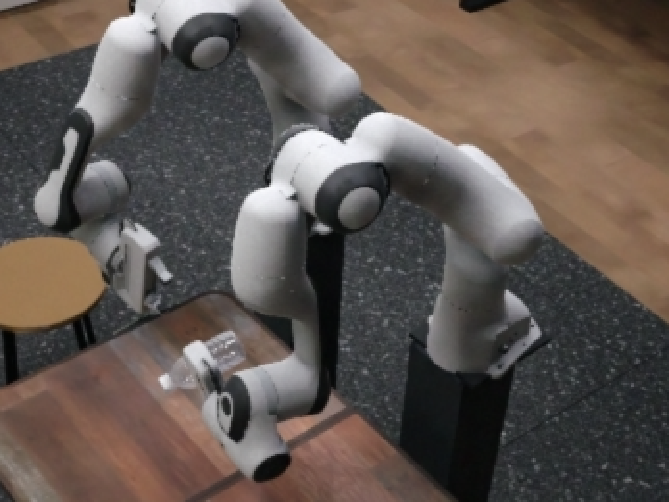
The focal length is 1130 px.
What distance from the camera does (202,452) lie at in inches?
80.51

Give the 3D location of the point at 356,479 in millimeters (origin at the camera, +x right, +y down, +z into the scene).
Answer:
(39, 408, 2011)

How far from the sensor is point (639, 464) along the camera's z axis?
2.943 meters

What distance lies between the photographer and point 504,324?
1994 millimetres

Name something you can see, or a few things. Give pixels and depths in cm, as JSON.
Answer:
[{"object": "stool", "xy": [29, 287], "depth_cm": 272.0}]

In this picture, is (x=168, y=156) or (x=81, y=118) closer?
(x=81, y=118)

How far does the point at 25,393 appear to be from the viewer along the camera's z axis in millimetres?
2139

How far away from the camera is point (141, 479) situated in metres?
1.994

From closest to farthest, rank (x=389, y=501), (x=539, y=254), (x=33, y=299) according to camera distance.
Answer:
(x=389, y=501), (x=33, y=299), (x=539, y=254)

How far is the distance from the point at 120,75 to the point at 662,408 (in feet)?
6.258

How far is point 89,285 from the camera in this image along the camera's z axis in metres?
2.733

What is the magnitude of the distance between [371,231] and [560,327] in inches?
27.38

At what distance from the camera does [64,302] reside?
2.683 m

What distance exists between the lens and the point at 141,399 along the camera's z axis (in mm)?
2139

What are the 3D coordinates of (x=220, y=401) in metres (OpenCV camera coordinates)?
(-0.182, 0.239, 1.804)

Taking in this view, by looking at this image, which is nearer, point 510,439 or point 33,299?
point 33,299

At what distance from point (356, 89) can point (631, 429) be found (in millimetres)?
1450

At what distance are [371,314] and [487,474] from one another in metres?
1.124
